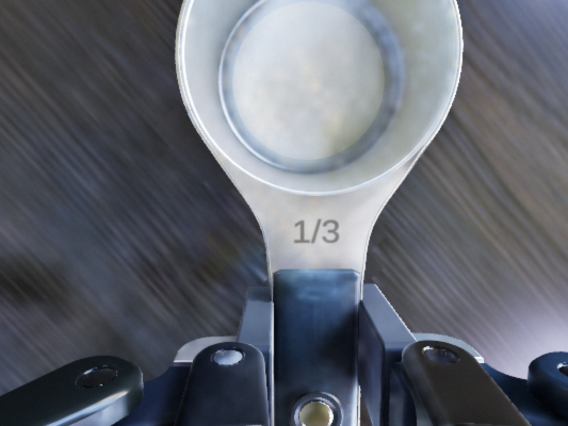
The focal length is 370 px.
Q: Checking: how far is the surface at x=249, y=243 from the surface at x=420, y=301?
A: ~7.2 centimetres
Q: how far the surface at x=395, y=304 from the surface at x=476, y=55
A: ~9.9 centimetres
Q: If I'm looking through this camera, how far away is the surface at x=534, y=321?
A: ~15.3 centimetres
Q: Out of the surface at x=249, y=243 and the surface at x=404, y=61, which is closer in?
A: The surface at x=404, y=61
